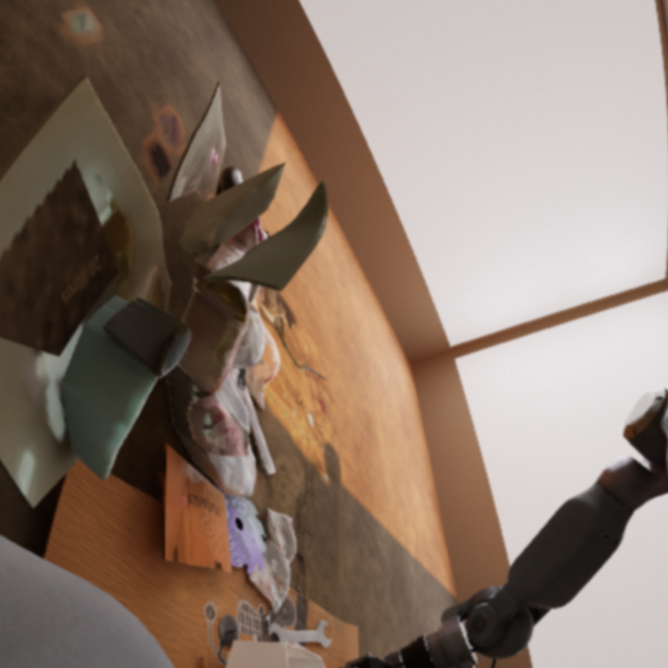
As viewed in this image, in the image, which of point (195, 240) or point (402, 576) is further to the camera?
point (402, 576)

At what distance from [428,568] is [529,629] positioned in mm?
1931

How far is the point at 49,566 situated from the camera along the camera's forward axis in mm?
251

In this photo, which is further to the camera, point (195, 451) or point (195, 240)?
point (195, 451)

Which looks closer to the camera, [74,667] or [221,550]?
[74,667]

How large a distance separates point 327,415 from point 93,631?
4.679 ft

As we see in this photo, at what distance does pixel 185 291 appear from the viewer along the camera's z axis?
1045 millimetres

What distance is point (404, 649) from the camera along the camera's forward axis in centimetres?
55.0

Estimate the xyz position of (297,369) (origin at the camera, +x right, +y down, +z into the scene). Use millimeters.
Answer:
(-121, 115, 1543)

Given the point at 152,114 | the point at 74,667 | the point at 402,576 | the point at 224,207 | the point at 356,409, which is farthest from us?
the point at 356,409

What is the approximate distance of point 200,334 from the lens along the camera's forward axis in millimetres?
579

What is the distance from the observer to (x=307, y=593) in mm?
1041

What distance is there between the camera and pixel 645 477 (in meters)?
0.477

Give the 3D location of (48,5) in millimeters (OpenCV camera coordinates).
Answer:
(-674, -795, 785)

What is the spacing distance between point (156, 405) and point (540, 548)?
0.677 metres

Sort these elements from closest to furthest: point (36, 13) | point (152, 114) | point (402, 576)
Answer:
point (36, 13) → point (152, 114) → point (402, 576)

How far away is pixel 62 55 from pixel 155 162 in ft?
1.236

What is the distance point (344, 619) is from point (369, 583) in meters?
0.276

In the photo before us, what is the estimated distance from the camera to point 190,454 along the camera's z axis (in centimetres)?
85.1

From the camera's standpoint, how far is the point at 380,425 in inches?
93.41

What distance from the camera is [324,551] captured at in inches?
47.87

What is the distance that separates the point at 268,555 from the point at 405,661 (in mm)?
450

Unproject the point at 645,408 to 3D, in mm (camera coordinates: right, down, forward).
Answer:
(389, 81, 492)
